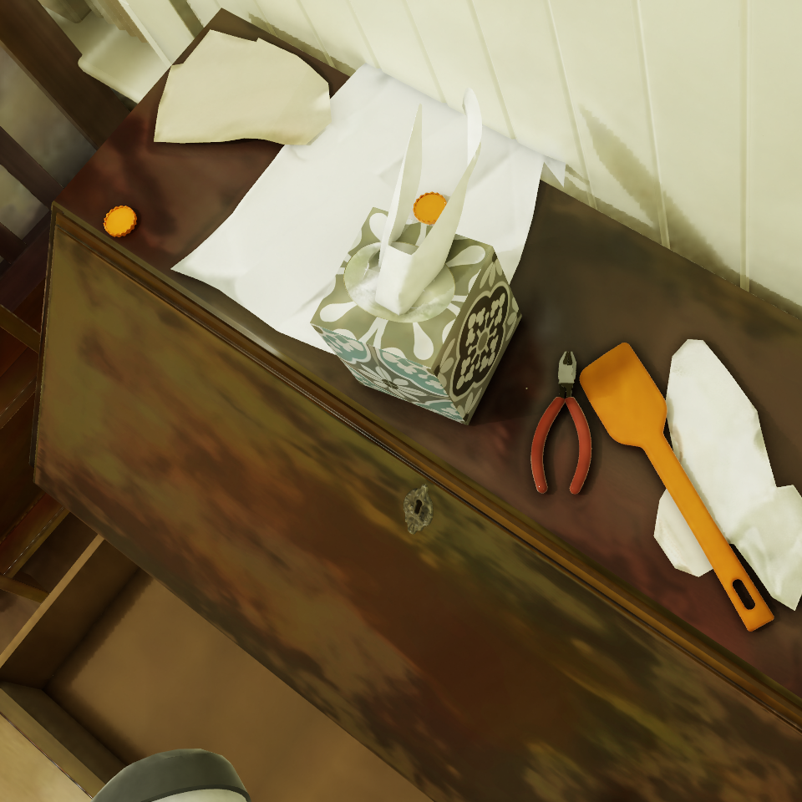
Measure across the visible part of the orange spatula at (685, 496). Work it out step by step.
Real size ≈ 25.7 cm
Edges: (600, 357), (764, 624)
Size in the image = √((764 - 600)² + (624 - 357)²) = 313 px
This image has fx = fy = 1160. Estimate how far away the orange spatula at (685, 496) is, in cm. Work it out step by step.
Distance from the camera = focal length × real size / size in the image = 1160 × 25.7 / 313 = 95.2 cm
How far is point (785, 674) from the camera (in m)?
0.88
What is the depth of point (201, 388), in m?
1.11
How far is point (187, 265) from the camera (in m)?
1.10
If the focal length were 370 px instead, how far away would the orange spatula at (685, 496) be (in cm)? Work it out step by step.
Distance from the camera = focal length × real size / size in the image = 370 × 25.7 / 313 = 30.4 cm
